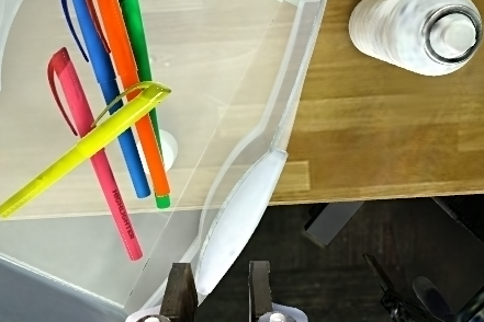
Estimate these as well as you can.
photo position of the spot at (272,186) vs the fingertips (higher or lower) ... higher
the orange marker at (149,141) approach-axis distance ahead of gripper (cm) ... 11.2
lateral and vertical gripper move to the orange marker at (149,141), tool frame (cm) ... left 4.5 / up 3.0
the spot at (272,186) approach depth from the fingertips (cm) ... 6.9
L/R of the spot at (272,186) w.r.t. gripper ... right
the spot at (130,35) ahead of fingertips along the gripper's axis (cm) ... 12.0
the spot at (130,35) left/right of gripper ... left
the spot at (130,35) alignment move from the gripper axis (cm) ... left 5.5 / up 8.9
